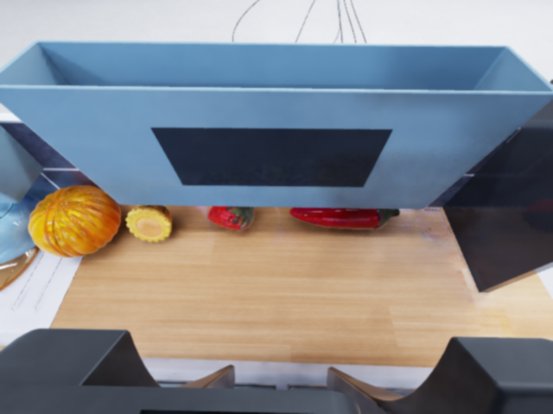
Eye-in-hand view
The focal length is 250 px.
Operator: I need the actual distance from the orange pumpkin at (94, 218) to the translucent orange-brown disc at (15, 268), not the on-screen one. Answer in centimeters.
Robot: 8 centimetres
Operator: quick q: the orange pumpkin at (94, 218) farther from cam than pixel (257, 127)?
Robot: Yes
Operator: pixel (334, 195) or pixel (407, 145) nearer to camera
Robot: Pixel (407, 145)
